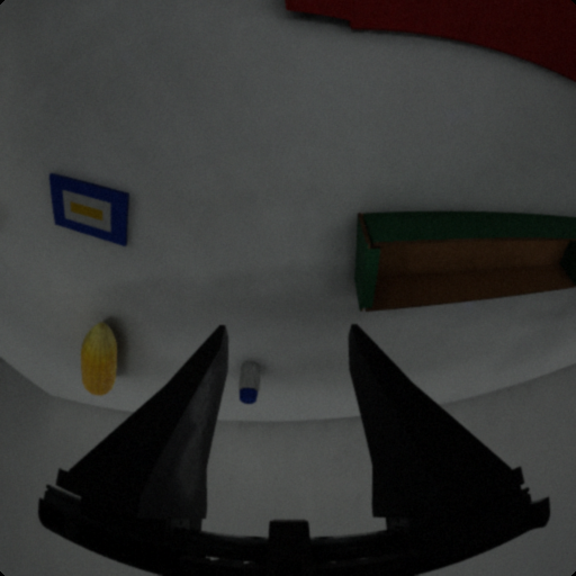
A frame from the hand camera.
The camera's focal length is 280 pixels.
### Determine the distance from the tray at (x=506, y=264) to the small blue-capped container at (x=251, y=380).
~0.277 meters.

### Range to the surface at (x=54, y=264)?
~0.199 meters.

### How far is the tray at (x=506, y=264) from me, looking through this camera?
~0.189 meters.

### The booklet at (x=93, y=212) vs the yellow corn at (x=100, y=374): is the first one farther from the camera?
No.

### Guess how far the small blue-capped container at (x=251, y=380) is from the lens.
~0.287 meters.

